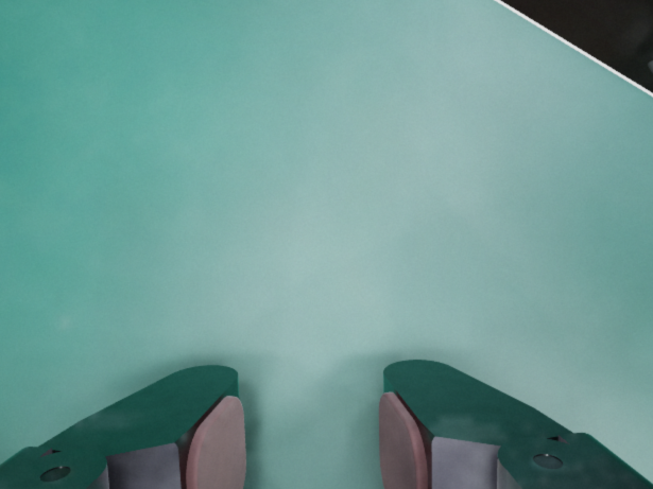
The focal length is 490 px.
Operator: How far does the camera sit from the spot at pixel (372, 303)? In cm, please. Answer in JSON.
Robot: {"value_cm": 17.1}
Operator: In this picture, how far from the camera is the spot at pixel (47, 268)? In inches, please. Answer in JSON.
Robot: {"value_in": 6.9}
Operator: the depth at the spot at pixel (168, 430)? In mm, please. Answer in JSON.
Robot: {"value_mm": 108}
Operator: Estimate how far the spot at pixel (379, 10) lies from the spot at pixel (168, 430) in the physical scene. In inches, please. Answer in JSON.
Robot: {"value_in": 7.1}
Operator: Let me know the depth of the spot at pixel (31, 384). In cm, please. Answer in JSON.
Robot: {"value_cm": 16.3}
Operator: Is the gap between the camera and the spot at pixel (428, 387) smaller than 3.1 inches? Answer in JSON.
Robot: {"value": false}
